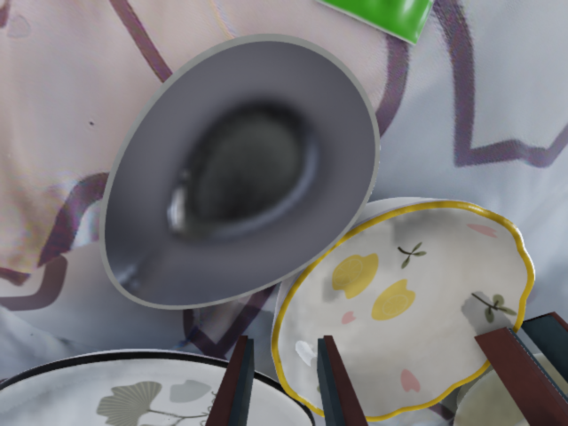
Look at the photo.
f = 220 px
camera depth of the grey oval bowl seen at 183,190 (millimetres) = 120
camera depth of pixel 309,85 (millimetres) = 90
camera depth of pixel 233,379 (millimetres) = 87
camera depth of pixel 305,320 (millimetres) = 153
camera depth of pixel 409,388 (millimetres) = 156
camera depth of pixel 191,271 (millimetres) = 111
